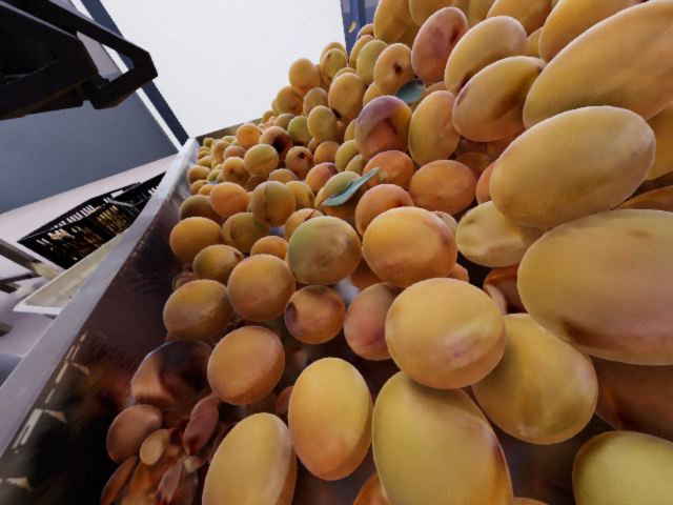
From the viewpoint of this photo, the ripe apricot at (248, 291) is 12 cm away.
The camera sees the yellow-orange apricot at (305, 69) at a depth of 26 cm.
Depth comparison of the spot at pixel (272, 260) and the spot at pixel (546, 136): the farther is the spot at pixel (272, 260).
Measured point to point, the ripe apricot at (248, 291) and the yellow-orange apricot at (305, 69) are 31 cm apart.
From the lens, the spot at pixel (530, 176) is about 7 cm away.
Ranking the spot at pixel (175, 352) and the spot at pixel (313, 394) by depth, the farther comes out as the spot at pixel (175, 352).
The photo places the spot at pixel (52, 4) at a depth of 14 cm.
